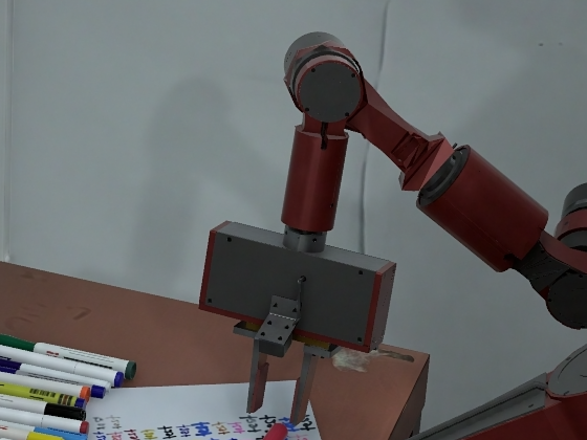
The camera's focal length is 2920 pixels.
The distance from the camera to the spot at pixel (49, 136) exceeds that to the white marker at pixel (102, 363) by 0.61 m.
The spot at pixel (455, 200) and the spot at pixel (375, 233) differ in depth, and the closer of them is the spot at pixel (455, 200).
The range from the camera to the spot at pixel (484, 23) is 3.07 m.
